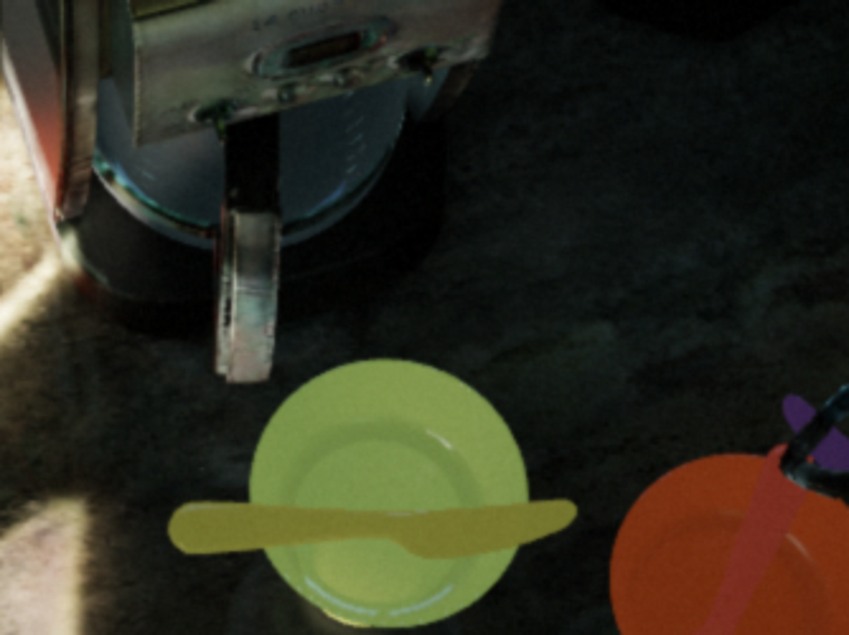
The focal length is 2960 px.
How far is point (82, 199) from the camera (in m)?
1.36
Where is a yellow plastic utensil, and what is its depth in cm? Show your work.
Location: (296, 527)
Endpoints: (168, 531), (561, 529)
Apparent span = √((561 − 168)² + (531 − 529)²) = 393 px
Real span ≈ 16.8 cm
Depth = focal length × real span / apparent span = 2960 × 16.8 / 393 = 126.5 cm
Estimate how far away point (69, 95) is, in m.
1.22
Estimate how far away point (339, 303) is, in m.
1.43
